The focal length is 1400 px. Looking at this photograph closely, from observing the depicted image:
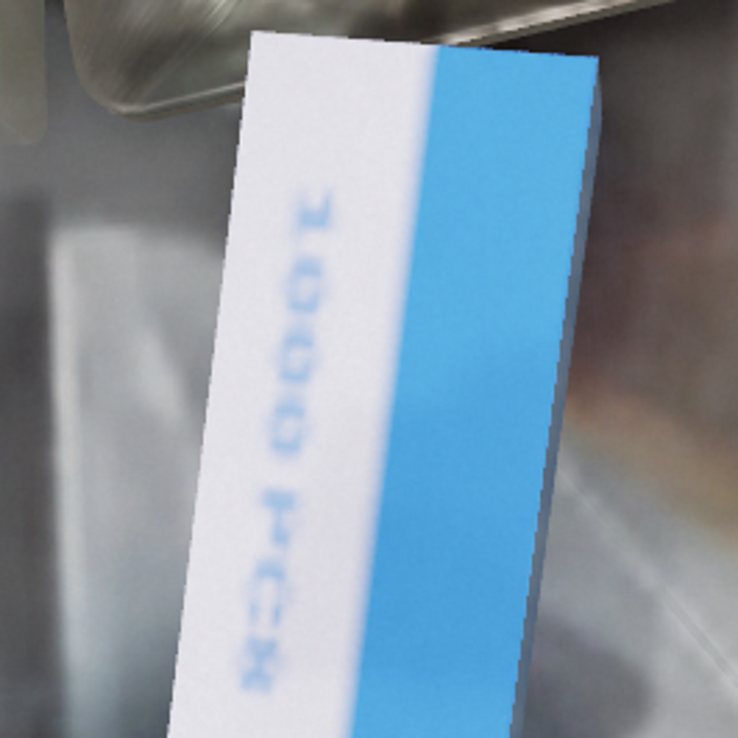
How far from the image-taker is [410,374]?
0.150 m

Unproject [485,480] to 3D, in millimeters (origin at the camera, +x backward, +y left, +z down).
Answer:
(-147, -12, 12)

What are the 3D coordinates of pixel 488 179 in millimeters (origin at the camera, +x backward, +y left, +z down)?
(-151, -13, -19)

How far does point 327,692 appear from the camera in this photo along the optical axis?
0.148m

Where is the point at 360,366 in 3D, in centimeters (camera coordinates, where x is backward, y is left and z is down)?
(-15.1, 0.1, 0.0)

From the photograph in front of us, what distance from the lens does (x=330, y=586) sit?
149 mm

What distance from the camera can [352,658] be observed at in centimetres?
14.7

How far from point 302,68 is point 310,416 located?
3.7 centimetres

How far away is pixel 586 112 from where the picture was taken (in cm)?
15.0

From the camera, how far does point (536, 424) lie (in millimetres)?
147

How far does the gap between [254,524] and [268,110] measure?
0.045 m

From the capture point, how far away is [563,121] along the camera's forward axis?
150 millimetres

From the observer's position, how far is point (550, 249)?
0.149 meters

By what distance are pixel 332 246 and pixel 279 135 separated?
0.53 inches

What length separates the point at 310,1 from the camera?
17.6cm
